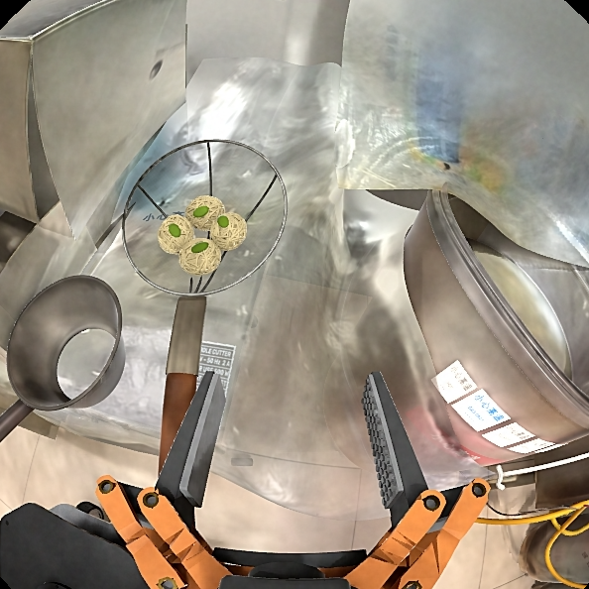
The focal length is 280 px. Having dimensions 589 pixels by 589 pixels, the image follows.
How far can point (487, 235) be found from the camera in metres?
0.57

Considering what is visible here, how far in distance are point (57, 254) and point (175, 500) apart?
0.34 m

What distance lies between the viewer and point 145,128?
262 mm

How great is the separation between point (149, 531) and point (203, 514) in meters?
0.85

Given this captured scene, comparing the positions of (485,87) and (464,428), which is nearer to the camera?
(464,428)

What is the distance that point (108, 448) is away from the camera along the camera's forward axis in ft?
2.31

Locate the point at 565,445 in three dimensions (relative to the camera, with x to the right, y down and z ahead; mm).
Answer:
(644, 351, 360)

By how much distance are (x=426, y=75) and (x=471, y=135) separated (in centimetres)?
14.3

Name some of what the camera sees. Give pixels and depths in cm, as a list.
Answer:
- yellow gas hose (493, 522): 41.2 cm
- long handled ladle (39, 341): 23.0 cm
- pale noodles (215, 202): 36.9 cm

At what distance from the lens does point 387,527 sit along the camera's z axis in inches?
26.34

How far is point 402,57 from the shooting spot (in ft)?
1.08

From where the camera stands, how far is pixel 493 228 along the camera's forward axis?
548 mm

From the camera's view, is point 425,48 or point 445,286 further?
point 425,48

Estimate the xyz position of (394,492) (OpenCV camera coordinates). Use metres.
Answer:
(0.036, 0.070, 0.077)

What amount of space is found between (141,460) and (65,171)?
2.977 ft

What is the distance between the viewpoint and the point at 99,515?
0.53m

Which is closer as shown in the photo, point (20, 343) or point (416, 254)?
point (20, 343)

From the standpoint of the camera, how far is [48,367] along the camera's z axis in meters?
0.23
